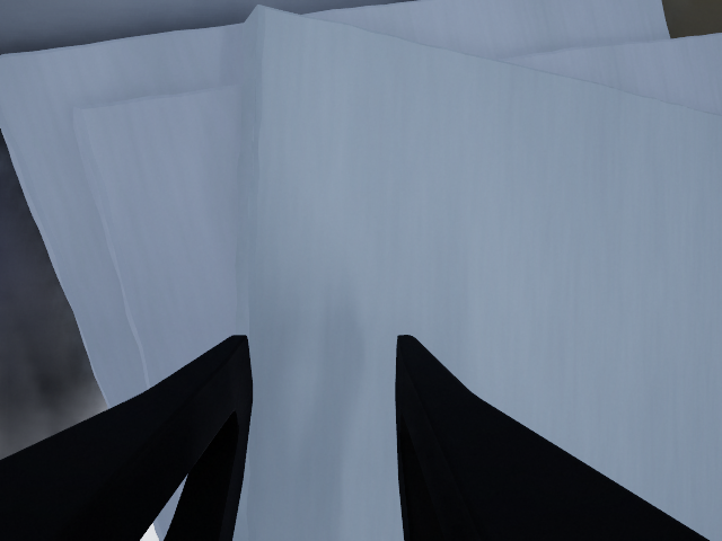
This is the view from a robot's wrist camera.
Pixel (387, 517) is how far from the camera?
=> Close to 137 millimetres.
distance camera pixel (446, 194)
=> 145 millimetres.
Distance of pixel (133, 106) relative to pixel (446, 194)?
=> That's roughly 69 millimetres.
